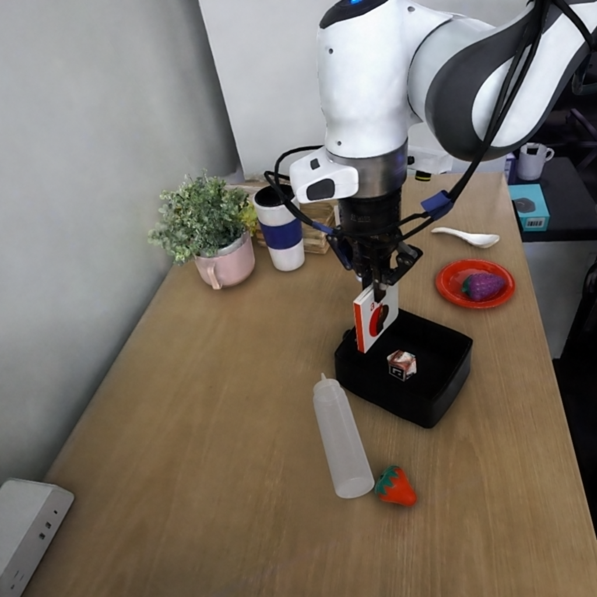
Input: What distance separates the strawberry toy at column 399, row 488 from the camera? Report lengths in cm. Leave out the unit.
Output: 55.7
Input: distance from camera to the white squeeze bottle at column 353, row 478? Report lengths in cm. Leave out the unit.
Output: 56.1
Input: How far from the camera would you say the small reddish-brown cube at column 407, row 362 is? Report lengths in cm. Leave out the unit.
Output: 68.6
Input: Camera distance of the pink mug at column 213, row 269? Report lengths in cm. Leave out the unit.
Output: 90.3
Input: Is the travel cup at column 279, row 235 farther from the camera than the white board book at column 378, row 322? Return a boolean.
Output: True
Input: What's the camera depth reading for the green plant at column 210, row 244? Report lengths in cm. Leave out the unit.
Output: 87.4
Input: How far apart, point to point, are the white board book at column 378, row 322 and the travel cup at column 279, row 235? Report lengths in cm. Leave out the unit.
Output: 30.5
Input: How much extra depth does the spot at pixel column 253, row 342 have over the spot at pixel column 561, row 23? Report lengths in cm. Leave out the unit.
Output: 48.0
